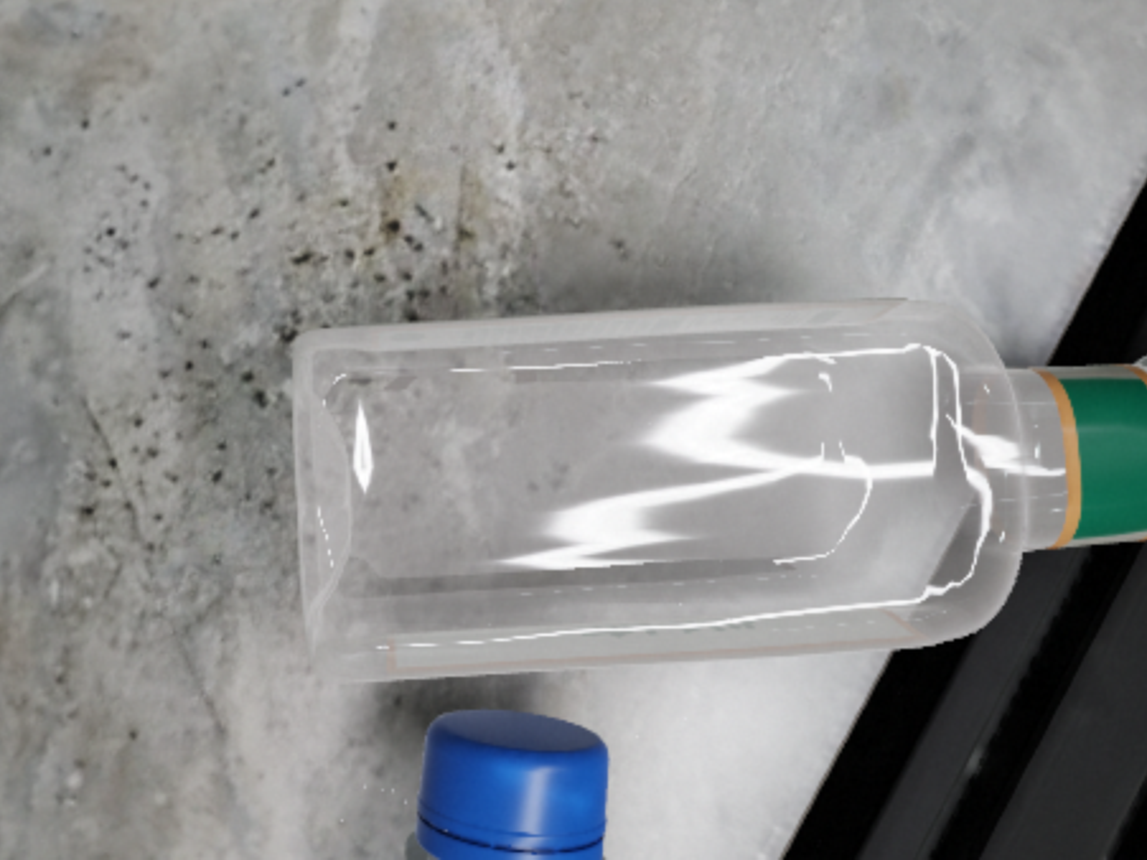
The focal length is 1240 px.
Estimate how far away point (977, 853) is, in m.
0.226
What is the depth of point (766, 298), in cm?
23.2
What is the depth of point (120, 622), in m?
0.226
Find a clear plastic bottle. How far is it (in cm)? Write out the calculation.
Position in the image: (502, 484)
Endpoints: (753, 302), (774, 658)
Span in pixels = sqrt((774 - 753)^2 + (658 - 302)^2) = 357 px
Real span ≈ 5.2 cm
Distance = focal length * real span / span in pixels = 1240 * 5.2 / 357 = 18.1 cm
